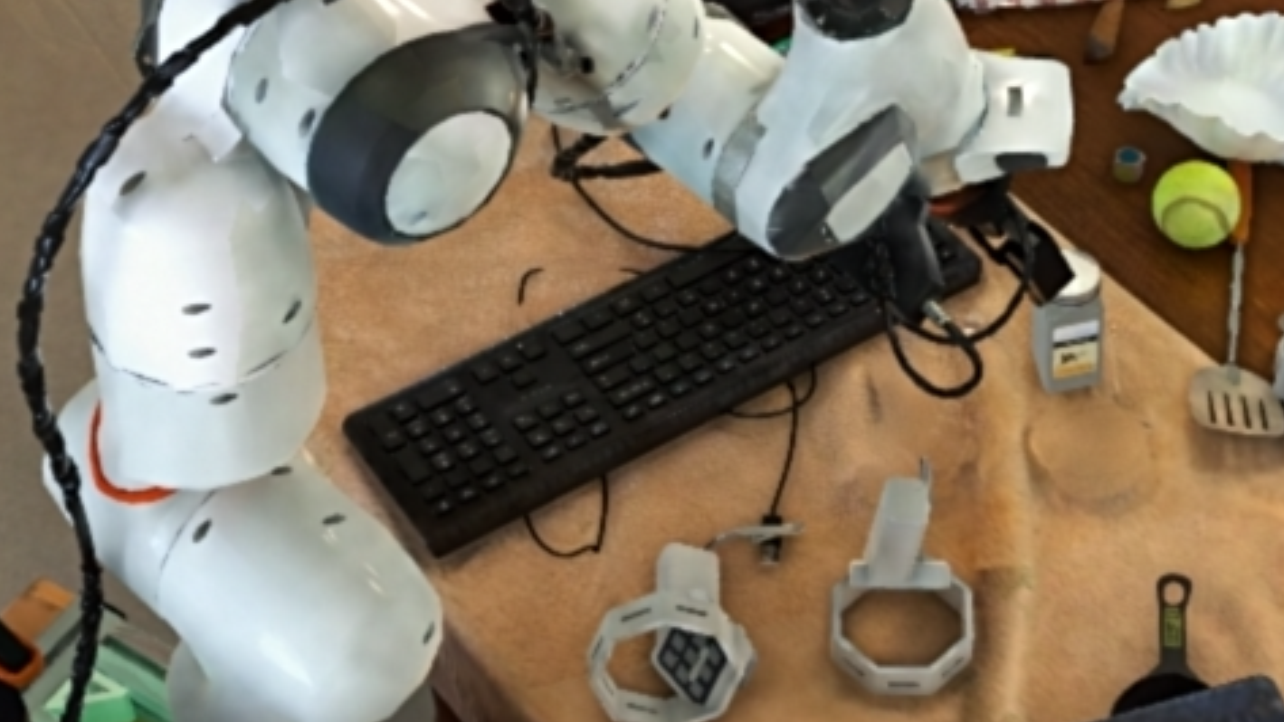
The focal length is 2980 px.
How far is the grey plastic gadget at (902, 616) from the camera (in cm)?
200.0
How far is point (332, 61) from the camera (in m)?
1.338
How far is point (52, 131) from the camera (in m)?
3.386
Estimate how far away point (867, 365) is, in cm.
211.7
